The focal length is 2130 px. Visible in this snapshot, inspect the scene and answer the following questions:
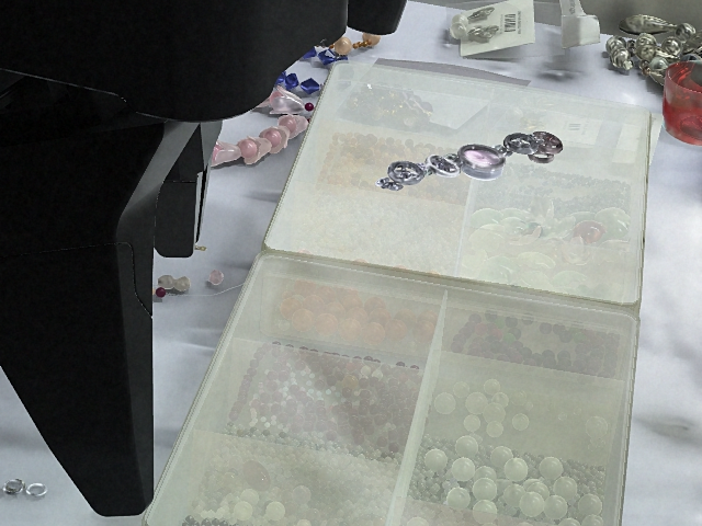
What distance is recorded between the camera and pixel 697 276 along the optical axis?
0.846 metres

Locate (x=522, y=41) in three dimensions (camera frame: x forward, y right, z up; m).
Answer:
(1.011, 0.082, 0.105)

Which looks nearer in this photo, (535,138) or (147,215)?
(147,215)

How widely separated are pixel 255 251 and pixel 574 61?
0.260 m

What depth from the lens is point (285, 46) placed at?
29.3cm

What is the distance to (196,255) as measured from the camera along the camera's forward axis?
82.1 centimetres

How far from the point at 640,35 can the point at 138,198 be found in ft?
2.300

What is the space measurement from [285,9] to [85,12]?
0.091 ft

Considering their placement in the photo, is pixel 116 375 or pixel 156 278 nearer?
pixel 116 375

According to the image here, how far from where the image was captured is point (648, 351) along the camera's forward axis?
2.597ft

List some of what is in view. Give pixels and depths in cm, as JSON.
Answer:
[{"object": "blue crystal bracelet", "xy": [309, 87], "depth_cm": 95.3}, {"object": "jewellery", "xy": [485, 162], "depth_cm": 80.8}]

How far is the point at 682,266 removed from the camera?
852 millimetres

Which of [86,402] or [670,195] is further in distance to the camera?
[670,195]

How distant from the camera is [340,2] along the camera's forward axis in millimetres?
309

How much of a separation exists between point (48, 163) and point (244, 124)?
56.5cm

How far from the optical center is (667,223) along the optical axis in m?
0.885

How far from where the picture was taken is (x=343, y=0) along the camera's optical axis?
310 mm

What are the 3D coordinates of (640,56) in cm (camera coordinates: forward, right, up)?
(102.3, 13.9, 9.9)
